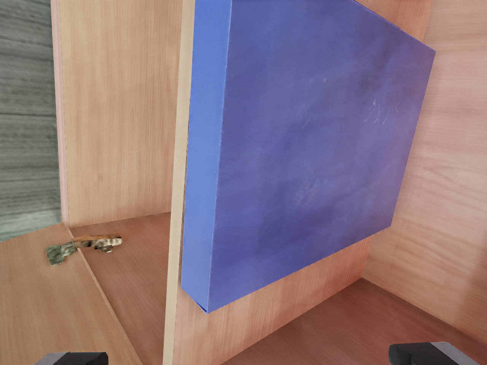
Q: How far to go forward till I'm level with the blue folder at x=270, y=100 (millimeters)?
A: 105 millimetres
Q: How far should I advance the hand so its fingertips are level with the spot at x=218, y=167 (millimeters)?
A: 95 millimetres
Q: In the gripper's camera frame: up or down to point at the spot at x=277, y=87?
A: up
Q: Need to align with the blue folder: what's my horizontal and vertical correction (millimeters)?
A: right 17 millimetres, then up 114 millimetres
Q: does the gripper's pointing line pass within 40 millimetres of the spot at x=211, y=147
Reply YES or NO.
A: NO
